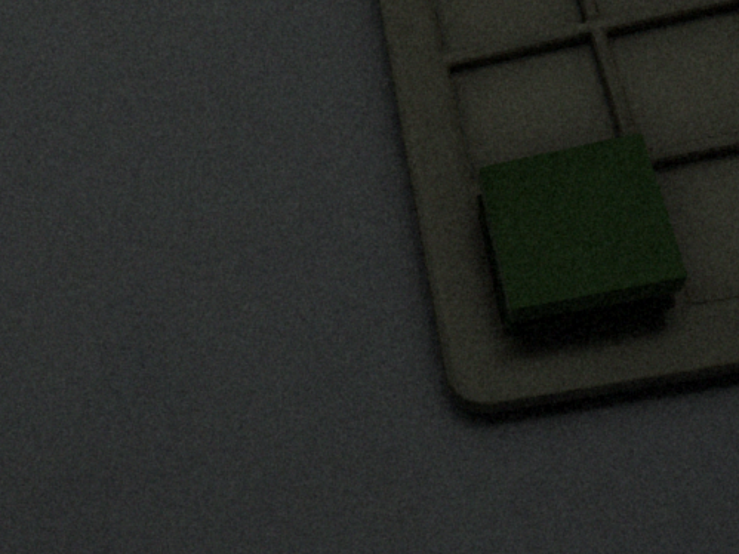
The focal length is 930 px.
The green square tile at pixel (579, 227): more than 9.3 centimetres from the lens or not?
yep
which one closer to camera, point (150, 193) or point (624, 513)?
point (624, 513)
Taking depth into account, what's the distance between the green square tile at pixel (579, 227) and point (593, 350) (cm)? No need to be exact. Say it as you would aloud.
two centimetres
